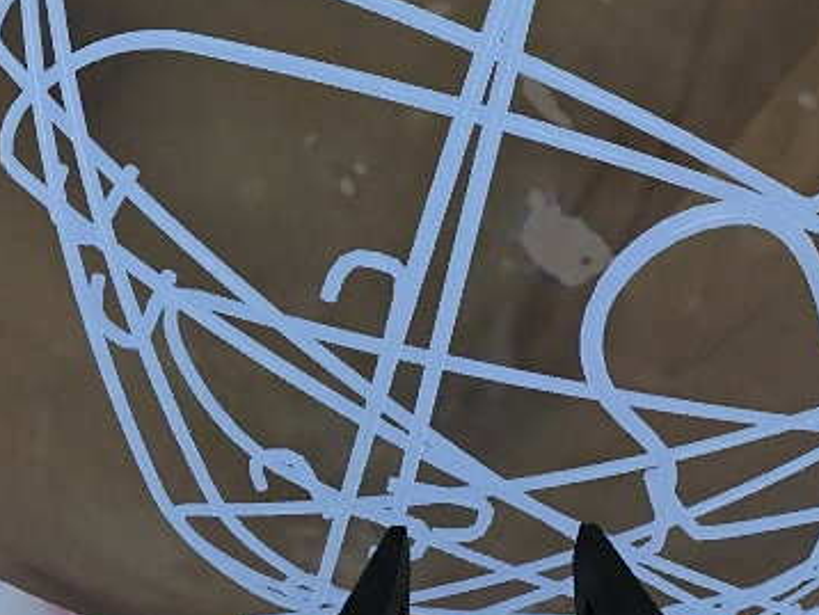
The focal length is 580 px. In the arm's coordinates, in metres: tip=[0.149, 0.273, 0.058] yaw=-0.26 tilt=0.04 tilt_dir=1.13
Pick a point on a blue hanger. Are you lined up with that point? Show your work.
Blue hanger: pixel (737, 213)
Going straight down, the gripper lands at: (483, 347)
Offset right in the picture ≈ 0.044 m
Offset up in the picture ≈ 0.061 m
Picture right, in the arm's axes = (cos(yaw), sin(yaw)) = (cos(-0.26), sin(-0.26)) = (0.966, -0.257)
Picture up, in the arm's axes = (-sin(yaw), cos(yaw)) = (0.257, 0.966)
Move = offset right × picture right + offset up × picture up = 0.044 × (0.966, -0.257) + 0.061 × (0.257, 0.966) = (0.058, 0.048) m
New position = tip + move = (0.149, 0.273) + (0.058, 0.048) = (0.207, 0.321) m
Length of the move = √(0.058² + 0.048²) = 0.075 m
Lined up (within 0.02 m)? 0.075 ≥ 0.02, so no
